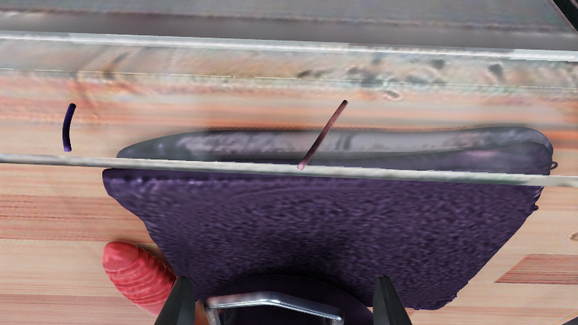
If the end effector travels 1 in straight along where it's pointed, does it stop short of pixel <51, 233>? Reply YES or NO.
YES
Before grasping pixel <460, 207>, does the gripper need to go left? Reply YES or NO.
NO
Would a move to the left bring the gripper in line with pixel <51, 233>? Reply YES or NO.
YES
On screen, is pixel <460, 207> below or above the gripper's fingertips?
above
